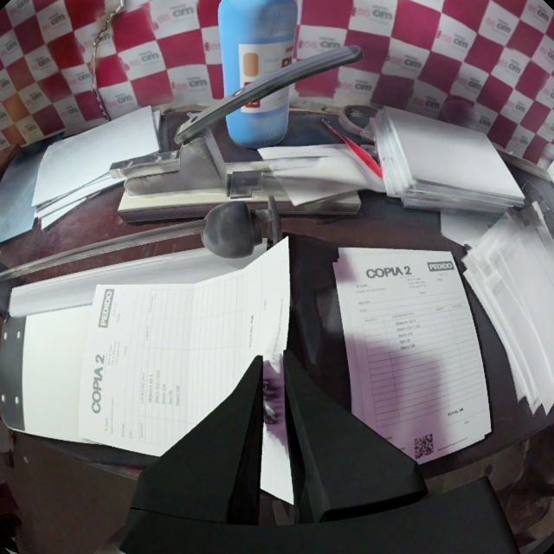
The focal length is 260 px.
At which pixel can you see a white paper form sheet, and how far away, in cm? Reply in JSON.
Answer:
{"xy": [415, 341], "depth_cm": 20.9}

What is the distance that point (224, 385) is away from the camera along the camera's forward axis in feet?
0.512

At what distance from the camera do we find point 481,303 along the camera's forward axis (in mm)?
224

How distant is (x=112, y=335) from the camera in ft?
0.611

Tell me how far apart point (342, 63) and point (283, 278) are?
6.23 inches

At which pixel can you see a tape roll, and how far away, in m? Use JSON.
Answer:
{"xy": [371, 112], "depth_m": 0.361}

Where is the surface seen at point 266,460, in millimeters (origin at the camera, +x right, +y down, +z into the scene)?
(-5, 91, 110)

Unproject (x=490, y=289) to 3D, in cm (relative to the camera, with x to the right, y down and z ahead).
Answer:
(23.9, 1.4, 22.9)

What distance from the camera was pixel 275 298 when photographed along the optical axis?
0.458ft

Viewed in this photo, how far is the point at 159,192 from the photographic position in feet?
0.830

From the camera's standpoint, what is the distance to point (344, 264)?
9.40 inches

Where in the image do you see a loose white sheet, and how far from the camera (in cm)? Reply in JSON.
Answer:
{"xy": [325, 165], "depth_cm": 27.5}

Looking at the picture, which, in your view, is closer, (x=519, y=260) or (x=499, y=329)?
(x=499, y=329)

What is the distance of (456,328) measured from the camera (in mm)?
214

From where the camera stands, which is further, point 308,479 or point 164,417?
point 164,417

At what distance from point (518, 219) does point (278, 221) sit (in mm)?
383

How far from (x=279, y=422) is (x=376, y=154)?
0.329 metres

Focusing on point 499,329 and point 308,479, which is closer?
point 308,479

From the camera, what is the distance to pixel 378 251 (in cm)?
24.9

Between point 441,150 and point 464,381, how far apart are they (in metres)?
0.277
